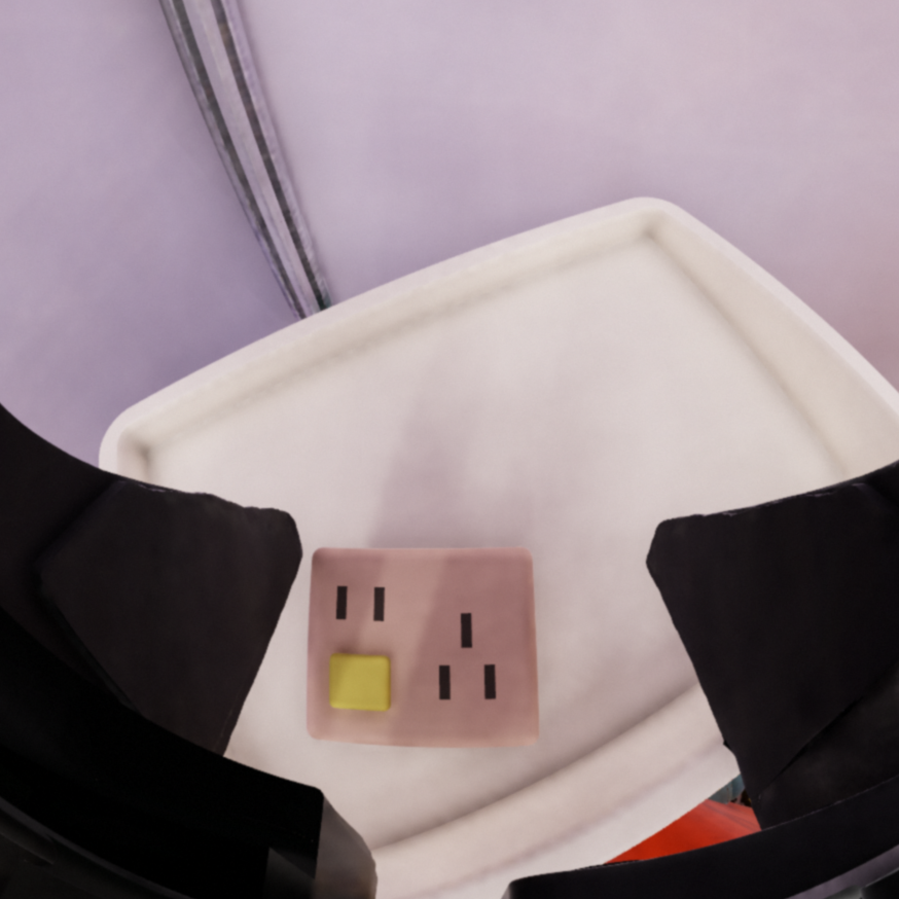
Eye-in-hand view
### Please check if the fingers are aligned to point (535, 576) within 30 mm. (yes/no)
no

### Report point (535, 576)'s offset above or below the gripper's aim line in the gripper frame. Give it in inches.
down: 1.9 in

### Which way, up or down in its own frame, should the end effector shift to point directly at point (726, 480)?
down

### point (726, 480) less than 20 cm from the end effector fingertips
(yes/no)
yes

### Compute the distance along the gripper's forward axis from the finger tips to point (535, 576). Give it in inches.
roughly 1.1 in

